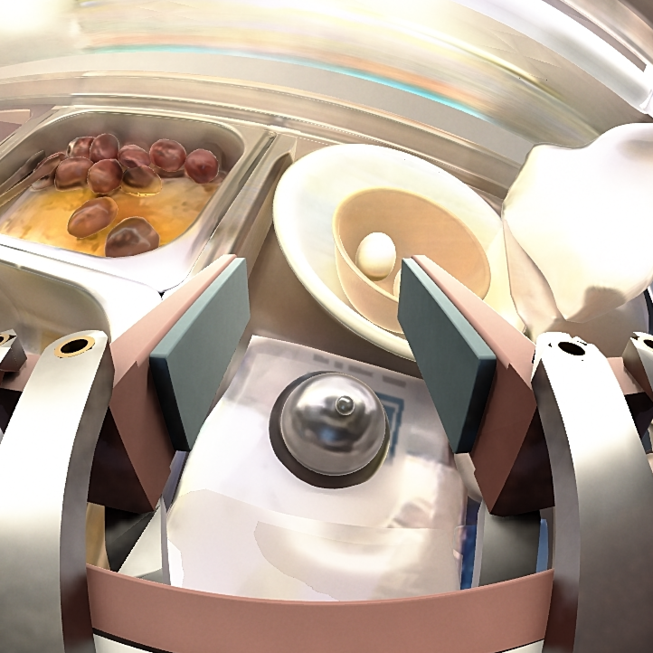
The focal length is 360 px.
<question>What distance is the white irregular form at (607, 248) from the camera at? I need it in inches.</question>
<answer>7.2</answer>
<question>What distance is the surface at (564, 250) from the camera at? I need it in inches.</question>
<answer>8.9</answer>
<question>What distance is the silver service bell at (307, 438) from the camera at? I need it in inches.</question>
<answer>8.2</answer>
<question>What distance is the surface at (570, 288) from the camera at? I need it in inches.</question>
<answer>8.2</answer>
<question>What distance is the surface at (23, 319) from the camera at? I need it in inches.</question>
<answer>9.6</answer>
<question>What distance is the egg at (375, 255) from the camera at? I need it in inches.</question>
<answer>12.6</answer>
